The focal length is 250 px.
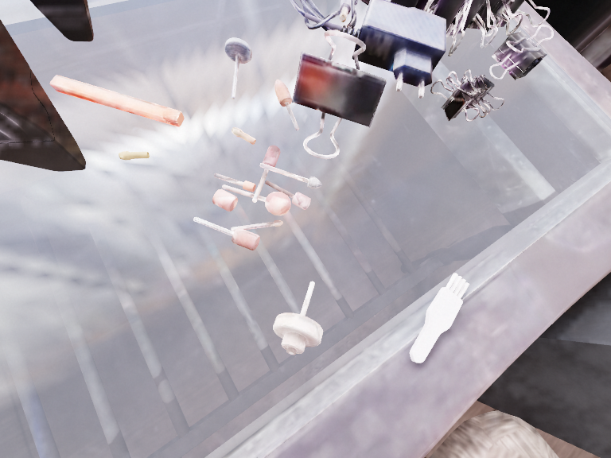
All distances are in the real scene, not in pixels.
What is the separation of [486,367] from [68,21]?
0.929 feet

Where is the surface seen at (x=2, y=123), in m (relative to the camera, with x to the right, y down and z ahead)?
(-0.074, -0.026, 0.065)

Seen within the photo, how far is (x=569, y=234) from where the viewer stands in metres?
0.182

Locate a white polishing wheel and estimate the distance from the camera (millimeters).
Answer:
(310, 333), 120 millimeters

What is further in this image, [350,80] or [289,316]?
[350,80]

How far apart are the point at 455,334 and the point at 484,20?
11.52 inches

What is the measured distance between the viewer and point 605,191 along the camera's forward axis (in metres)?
0.199

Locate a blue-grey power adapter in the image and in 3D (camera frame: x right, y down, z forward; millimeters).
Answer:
(395, 37), at (69, -145, 186)

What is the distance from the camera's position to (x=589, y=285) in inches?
6.72

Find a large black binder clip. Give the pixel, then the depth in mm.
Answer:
[352,91], 176 mm

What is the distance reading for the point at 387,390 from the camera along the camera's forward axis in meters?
0.138

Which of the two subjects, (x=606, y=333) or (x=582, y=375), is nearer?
(x=606, y=333)

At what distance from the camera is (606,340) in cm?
19.1

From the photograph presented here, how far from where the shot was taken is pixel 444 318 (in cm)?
14.8

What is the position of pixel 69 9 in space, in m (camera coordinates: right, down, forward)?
(-0.103, -0.096, 0.114)

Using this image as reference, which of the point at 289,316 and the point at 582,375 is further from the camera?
the point at 582,375

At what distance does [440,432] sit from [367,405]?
0.044m

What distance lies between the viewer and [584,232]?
0.184 meters

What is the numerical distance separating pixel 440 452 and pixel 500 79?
359 mm

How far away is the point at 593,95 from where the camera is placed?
233 mm
